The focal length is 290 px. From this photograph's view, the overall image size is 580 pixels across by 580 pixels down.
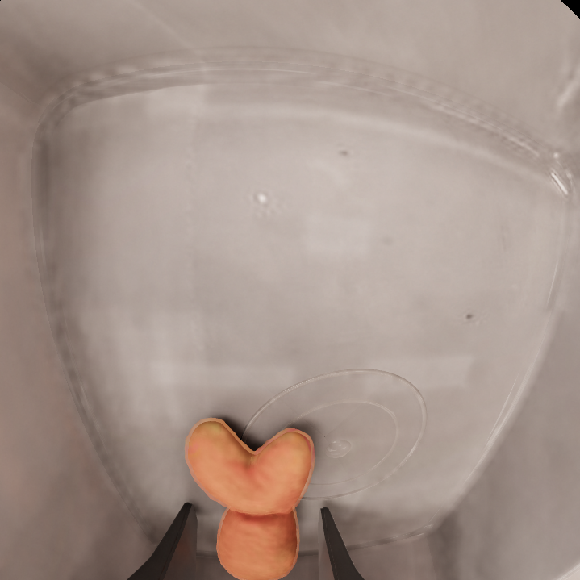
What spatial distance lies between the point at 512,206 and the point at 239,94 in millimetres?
70

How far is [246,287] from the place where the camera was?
5.8 cm

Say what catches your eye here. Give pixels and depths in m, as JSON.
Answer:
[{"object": "orange toy", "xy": [228, 474], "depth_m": 0.057}]

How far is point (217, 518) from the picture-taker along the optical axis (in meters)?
0.09

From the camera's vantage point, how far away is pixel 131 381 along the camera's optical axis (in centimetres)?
6.3

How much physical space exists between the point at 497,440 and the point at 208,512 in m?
0.12

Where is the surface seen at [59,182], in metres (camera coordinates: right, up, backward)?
(-0.050, 0.025, -0.046)

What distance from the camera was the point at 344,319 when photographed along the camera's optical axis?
6.3 cm

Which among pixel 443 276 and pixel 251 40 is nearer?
pixel 251 40

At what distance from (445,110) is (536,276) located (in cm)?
5.5

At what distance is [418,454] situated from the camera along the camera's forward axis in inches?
3.24

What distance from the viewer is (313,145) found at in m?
0.05

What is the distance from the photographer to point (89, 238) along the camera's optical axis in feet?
0.17

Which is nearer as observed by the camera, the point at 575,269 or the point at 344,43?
the point at 344,43

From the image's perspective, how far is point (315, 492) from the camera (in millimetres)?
83

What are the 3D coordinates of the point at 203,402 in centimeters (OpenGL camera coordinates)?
(-2.2, -2.8, -6.6)

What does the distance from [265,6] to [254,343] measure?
0.213ft
